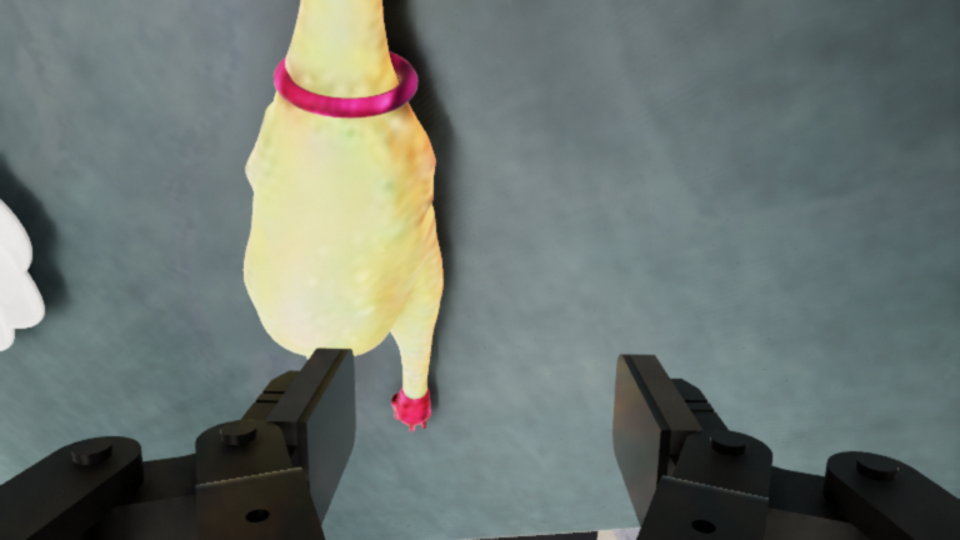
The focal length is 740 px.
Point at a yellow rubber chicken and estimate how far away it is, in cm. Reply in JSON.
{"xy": [353, 286], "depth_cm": 25.9}
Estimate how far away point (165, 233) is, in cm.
34.8
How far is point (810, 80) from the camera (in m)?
0.24
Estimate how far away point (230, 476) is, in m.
0.10
